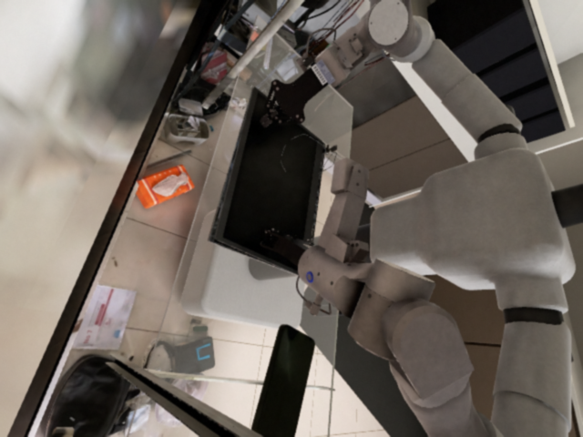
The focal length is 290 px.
- narrower than 10 inches, the orange tissue box at [146, 192]?
- yep
- Please report the distance between the lens and the black power bank.
- 18.8 inches
- what is distance between the light grey caddy at [172, 123] and the black power bank at [296, 360]
- 49.0 inches
